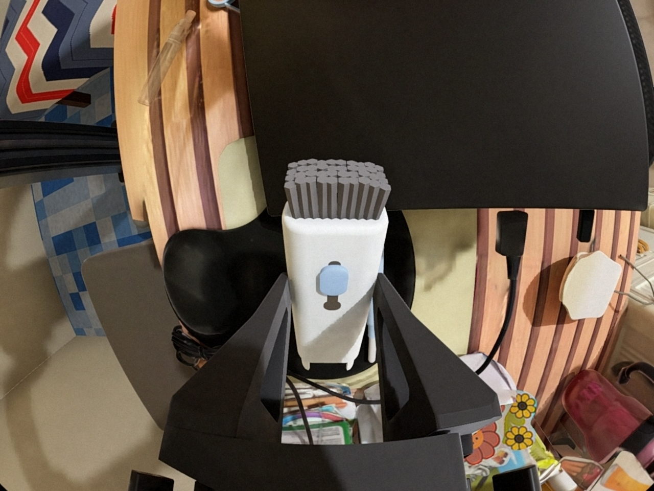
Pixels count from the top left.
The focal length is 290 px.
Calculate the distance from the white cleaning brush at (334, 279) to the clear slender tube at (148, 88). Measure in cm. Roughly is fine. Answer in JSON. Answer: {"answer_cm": 21}
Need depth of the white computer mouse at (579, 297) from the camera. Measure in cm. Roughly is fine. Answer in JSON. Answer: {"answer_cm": 18}
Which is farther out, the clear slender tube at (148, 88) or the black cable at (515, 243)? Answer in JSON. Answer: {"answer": "clear slender tube"}
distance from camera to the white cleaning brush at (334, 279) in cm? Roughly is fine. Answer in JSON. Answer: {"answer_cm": 11}
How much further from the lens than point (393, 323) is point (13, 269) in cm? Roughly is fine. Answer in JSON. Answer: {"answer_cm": 71}
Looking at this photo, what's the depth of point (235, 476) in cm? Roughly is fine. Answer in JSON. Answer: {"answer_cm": 5}
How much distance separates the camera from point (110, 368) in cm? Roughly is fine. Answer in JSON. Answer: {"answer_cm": 87}
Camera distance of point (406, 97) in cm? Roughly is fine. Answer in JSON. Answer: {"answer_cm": 12}
